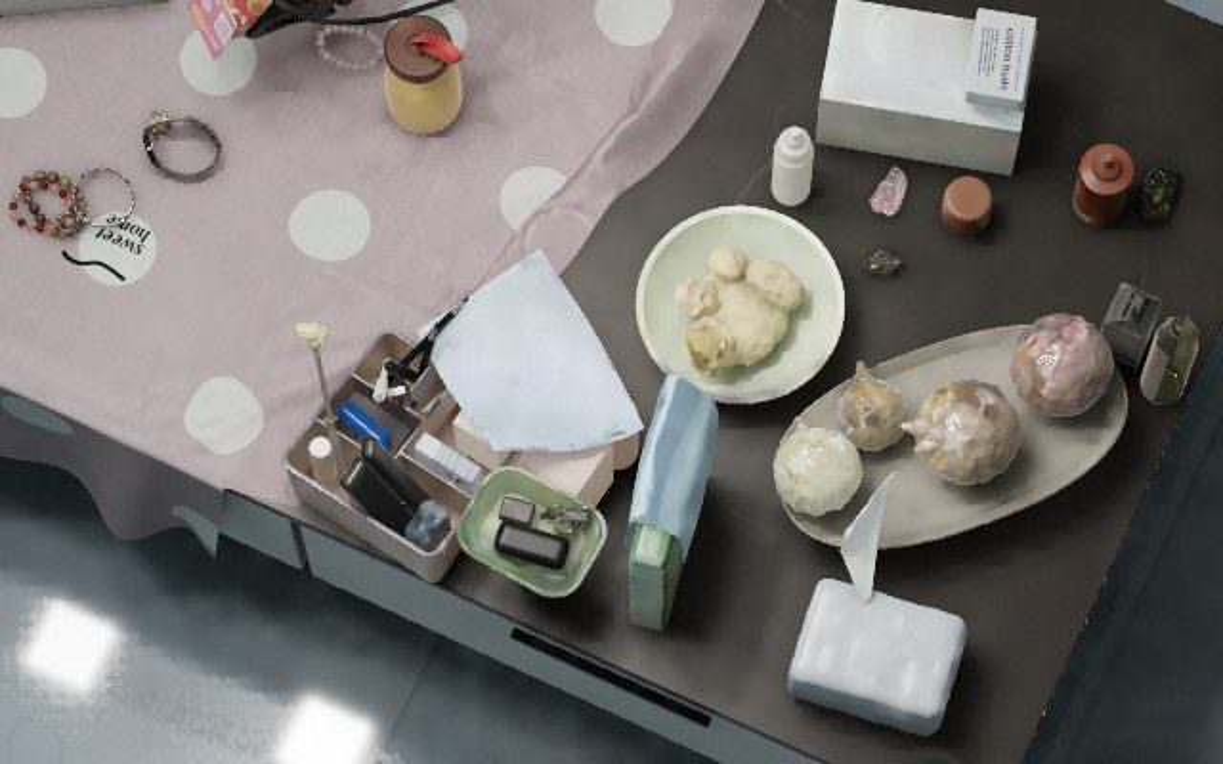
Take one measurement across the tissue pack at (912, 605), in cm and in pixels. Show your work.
Actual size ≈ 12.7 cm
Edge pixels: (825, 578), (963, 621)
Size in the image = √((963 - 825)² + (621 - 578)²) = 145 px
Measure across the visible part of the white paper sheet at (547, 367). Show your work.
Actual size ≈ 13.5 cm
Edge pixels: (470, 418), (596, 335)
Size in the image = √((596 - 470)² + (418 - 335)²) = 151 px
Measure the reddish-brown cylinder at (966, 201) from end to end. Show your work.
Actual size ≈ 5.8 cm
Edge pixels: (966, 175), (966, 236)
Size in the image = 236 - 175 = 61 px
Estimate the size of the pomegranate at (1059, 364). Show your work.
Actual size ≈ 9.1 cm
Edge pixels: (1022, 399), (1098, 330)
Size in the image = √((1098 - 1022)² + (399 - 330)²) = 103 px
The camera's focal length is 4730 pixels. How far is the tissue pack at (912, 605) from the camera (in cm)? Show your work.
Distance from the camera = focal length × actual size / size in the image = 4730 × 12.7 / 145 = 414.3 cm
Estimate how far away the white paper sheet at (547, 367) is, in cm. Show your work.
Distance from the camera = focal length × actual size / size in the image = 4730 × 13.5 / 151 = 422.9 cm
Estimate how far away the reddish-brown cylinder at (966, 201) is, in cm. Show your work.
Distance from the camera = focal length × actual size / size in the image = 4730 × 5.8 / 61 = 449.7 cm
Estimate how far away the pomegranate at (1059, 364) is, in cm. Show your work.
Distance from the camera = focal length × actual size / size in the image = 4730 × 9.1 / 103 = 417.9 cm
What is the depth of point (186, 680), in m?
4.682
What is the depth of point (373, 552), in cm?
427.0
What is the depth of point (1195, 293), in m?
4.338
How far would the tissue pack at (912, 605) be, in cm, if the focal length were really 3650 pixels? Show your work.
Distance from the camera = focal length × actual size / size in the image = 3650 × 12.7 / 145 = 319.7 cm
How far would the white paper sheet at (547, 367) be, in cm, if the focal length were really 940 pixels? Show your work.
Distance from the camera = focal length × actual size / size in the image = 940 × 13.5 / 151 = 84.0 cm
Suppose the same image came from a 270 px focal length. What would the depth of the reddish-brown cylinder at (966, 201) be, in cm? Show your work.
Distance from the camera = focal length × actual size / size in the image = 270 × 5.8 / 61 = 25.7 cm
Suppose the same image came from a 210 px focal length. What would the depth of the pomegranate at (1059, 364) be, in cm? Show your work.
Distance from the camera = focal length × actual size / size in the image = 210 × 9.1 / 103 = 18.6 cm
